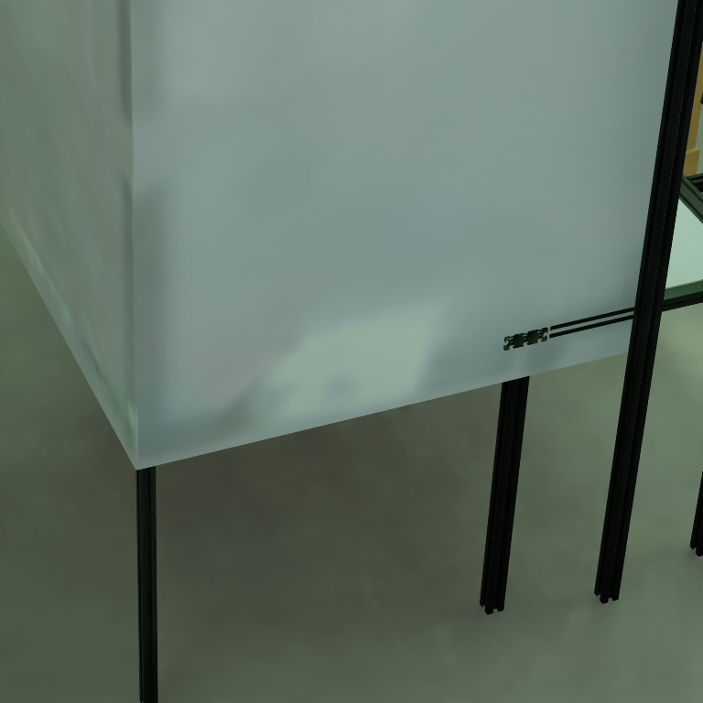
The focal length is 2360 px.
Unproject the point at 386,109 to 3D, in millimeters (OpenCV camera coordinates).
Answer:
(61, -418, 4071)

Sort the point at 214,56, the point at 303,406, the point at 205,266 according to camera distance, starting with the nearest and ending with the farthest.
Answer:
the point at 214,56
the point at 205,266
the point at 303,406

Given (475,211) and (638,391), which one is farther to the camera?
(638,391)

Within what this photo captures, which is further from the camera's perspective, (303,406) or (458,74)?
(303,406)

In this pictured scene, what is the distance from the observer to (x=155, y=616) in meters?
4.578

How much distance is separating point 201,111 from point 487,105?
1.795ft

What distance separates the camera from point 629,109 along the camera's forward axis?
169.27 inches

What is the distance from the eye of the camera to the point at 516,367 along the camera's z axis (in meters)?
4.572

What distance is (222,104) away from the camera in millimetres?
3924

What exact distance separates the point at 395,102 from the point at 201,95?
1.207 ft

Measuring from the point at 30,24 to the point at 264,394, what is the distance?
81.1 cm

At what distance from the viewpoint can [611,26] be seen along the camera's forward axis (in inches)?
164.04

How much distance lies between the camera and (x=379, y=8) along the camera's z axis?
3.940m

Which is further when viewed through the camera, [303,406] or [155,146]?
[303,406]

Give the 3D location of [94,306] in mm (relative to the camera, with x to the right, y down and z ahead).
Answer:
(-474, -84, 4352)

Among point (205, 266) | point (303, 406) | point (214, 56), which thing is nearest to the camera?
point (214, 56)

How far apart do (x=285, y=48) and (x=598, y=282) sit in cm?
92.7

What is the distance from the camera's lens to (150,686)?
4.702 metres

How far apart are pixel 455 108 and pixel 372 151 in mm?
167

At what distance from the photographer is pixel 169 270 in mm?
4083

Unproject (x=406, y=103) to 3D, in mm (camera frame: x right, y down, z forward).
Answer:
(96, -429, 4082)

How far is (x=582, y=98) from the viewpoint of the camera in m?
4.238

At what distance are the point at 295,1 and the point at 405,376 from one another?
88.8cm
